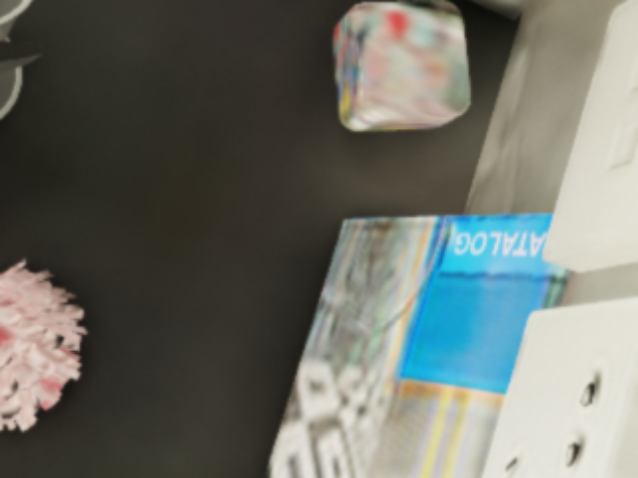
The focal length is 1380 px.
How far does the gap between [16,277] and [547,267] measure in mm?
198

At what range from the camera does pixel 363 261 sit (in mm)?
548

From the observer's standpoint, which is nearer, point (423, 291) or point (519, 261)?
point (519, 261)

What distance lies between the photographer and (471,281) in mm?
483

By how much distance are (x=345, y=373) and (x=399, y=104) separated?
0.106 m

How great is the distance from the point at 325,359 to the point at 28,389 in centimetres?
11.6

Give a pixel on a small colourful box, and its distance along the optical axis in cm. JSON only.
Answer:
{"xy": [407, 52], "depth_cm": 54.5}

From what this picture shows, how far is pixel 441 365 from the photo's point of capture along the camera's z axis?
0.481 meters

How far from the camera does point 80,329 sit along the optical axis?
0.528 m

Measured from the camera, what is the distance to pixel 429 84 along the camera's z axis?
0.545 meters

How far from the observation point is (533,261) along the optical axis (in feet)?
1.503

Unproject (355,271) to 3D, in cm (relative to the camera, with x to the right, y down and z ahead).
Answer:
(1.4, 1.3, 55.1)

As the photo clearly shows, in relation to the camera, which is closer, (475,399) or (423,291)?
(475,399)

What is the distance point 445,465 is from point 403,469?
0.075 ft

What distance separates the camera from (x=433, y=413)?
47.5 centimetres

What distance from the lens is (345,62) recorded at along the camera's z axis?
0.554 metres

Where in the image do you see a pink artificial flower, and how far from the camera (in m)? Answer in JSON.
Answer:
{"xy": [14, 371], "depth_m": 0.509}

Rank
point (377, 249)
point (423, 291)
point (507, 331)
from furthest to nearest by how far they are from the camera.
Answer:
point (377, 249) → point (423, 291) → point (507, 331)

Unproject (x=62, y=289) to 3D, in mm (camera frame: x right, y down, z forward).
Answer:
(-99, 20, 530)
